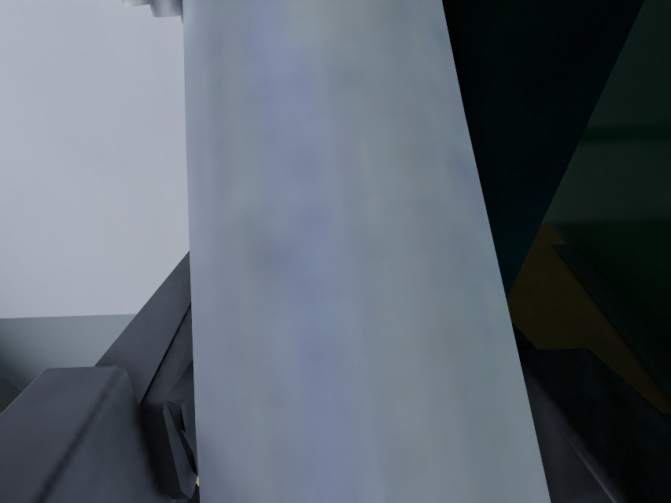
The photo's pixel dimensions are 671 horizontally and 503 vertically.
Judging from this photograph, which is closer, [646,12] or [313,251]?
[313,251]

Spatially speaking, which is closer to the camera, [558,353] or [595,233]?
[558,353]

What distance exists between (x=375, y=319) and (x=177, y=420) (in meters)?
0.027

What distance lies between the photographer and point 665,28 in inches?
33.11

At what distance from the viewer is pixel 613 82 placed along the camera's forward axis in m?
0.987

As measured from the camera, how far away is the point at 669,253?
2.808ft

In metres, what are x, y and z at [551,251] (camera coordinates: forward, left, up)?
(1.153, -0.659, 0.000)

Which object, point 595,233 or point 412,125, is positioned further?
point 595,233

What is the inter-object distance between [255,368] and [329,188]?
0.013 m

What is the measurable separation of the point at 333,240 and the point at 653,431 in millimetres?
25

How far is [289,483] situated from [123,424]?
0.057ft

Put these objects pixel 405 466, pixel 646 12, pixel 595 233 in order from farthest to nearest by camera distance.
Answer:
pixel 595 233
pixel 646 12
pixel 405 466

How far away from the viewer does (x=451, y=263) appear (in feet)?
0.079

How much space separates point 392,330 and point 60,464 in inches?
0.90

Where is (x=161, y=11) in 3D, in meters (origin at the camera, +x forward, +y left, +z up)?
(0.577, 0.289, 0.399)

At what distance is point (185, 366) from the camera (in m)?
0.039

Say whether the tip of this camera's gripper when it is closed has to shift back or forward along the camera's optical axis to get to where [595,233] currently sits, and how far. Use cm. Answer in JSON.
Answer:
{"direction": "forward", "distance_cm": 100.0}

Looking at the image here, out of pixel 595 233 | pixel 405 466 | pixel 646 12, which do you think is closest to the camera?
pixel 405 466

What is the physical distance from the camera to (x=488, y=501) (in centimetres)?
2.1

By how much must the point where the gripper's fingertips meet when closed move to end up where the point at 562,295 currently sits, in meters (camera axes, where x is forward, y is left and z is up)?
(0.952, -0.618, -0.114)

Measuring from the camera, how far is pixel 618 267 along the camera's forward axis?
0.995 metres

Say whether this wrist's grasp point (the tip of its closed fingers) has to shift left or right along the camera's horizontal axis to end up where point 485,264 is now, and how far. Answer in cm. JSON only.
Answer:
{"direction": "right", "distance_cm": 1.6}

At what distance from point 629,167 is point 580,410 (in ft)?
3.886

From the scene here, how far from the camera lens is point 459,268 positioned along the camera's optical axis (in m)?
0.025

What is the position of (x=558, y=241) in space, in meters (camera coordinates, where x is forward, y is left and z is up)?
(1.188, -0.698, 0.032)

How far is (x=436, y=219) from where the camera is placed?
0.025 metres

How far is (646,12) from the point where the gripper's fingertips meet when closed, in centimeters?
122.2
